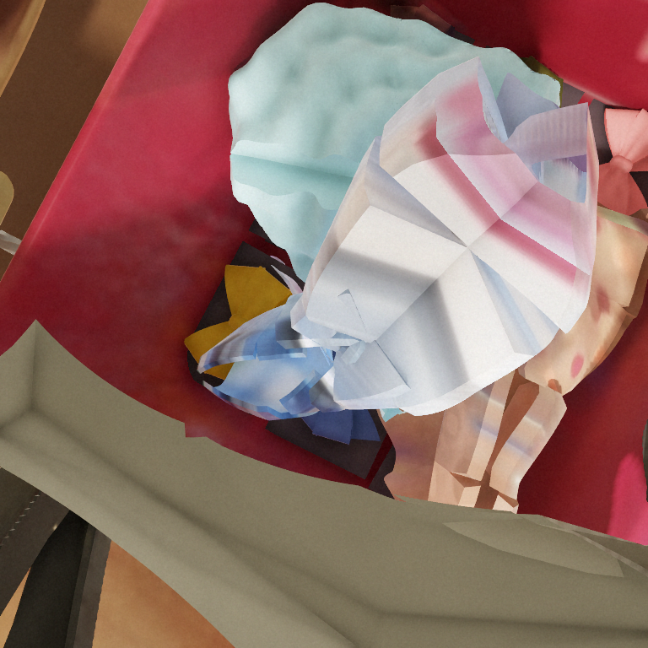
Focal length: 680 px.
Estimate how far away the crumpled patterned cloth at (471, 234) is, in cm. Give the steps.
True size ~ 16.1 cm
Edge pixels: (329, 411), (576, 104)
Apparent size = sqrt((576 - 329)**2 + (411 - 104)**2) = 394 px
Distance from the camera = focal length * true size / apparent size = 680 * 16.1 / 394 = 27.8 cm
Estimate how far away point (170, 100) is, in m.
0.317
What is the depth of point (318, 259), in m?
0.277
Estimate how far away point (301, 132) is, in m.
0.322
